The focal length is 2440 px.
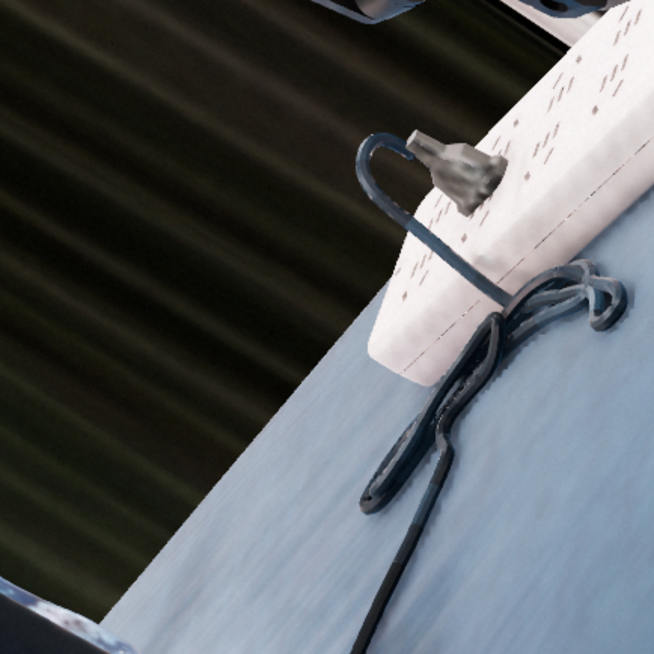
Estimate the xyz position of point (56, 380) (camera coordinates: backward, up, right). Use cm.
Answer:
(-133.4, -2.9, -14.6)

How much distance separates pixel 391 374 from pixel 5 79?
1.144 feet

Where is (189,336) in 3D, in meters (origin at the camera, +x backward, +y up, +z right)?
(-1.310, -0.005, -0.073)

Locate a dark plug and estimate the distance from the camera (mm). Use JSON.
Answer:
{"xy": [476, 180], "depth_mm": 878}

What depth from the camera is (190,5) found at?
1210 millimetres

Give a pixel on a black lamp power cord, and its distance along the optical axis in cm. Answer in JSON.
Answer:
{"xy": [493, 335], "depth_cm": 84.9}

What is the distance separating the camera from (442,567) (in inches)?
31.45

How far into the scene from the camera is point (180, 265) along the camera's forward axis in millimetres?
1287

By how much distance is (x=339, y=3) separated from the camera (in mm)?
509

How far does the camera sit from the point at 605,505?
0.700 meters

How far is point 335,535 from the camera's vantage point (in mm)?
931

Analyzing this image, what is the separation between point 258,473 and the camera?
1.095 meters

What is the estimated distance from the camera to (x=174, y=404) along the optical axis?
1333mm

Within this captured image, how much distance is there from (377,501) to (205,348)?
43.7 cm
